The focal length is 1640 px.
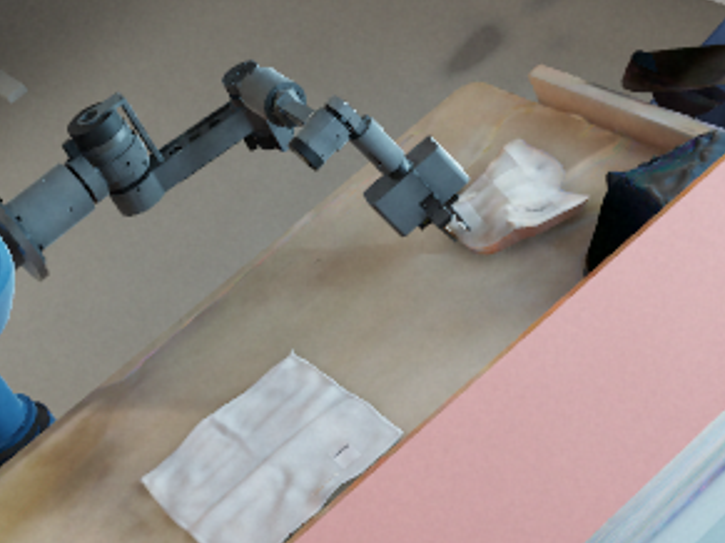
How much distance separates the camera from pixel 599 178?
100.16 inches

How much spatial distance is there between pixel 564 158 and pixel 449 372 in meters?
0.46

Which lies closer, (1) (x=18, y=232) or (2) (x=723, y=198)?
(2) (x=723, y=198)

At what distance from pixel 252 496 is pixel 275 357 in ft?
0.94

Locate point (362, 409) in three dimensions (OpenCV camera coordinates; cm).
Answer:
(0.0, 19.8, 236.0)

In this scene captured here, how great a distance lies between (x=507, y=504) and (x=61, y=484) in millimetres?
929

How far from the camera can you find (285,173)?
431.4 centimetres

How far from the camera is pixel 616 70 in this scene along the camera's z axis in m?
4.05

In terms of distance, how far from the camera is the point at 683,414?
1952mm

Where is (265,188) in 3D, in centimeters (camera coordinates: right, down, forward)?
(-25.5, -21.9, 429.9)

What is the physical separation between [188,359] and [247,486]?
14.01 inches

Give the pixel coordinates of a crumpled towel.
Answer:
[492, 200]

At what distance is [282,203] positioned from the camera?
4215 millimetres

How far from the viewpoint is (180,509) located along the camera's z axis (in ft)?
7.74

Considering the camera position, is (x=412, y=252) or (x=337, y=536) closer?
(x=337, y=536)

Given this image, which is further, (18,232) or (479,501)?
(18,232)

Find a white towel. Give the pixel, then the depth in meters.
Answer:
(232,454), 2.406 meters

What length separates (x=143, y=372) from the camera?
104.17 inches

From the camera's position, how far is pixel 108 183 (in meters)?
2.57
